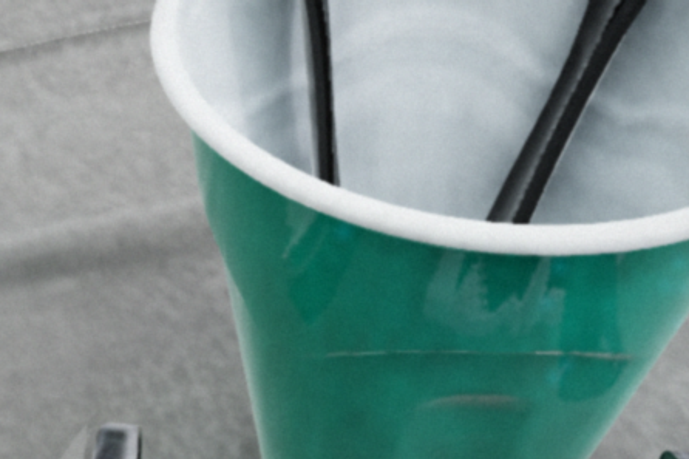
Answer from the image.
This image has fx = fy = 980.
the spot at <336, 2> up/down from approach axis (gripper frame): up: 0.078 metres
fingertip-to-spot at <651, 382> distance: 0.107 metres
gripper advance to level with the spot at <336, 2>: 0.034 metres
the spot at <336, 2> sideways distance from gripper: left: 0.007 metres
